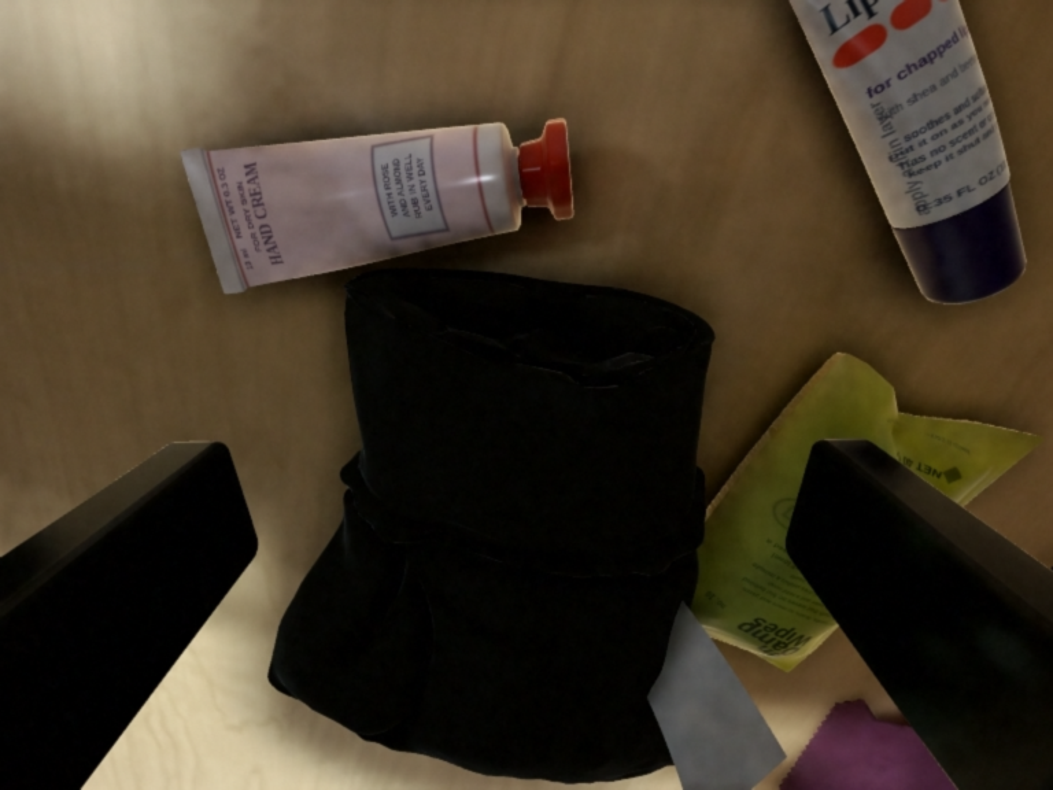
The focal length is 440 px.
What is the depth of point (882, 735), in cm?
17.1
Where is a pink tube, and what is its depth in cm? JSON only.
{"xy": [466, 177], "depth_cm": 8.0}
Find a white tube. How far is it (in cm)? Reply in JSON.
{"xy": [943, 158], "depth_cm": 8.0}
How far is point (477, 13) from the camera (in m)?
0.085
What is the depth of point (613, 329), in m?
0.087
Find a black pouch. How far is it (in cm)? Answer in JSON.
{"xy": [468, 578], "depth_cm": 9.8}
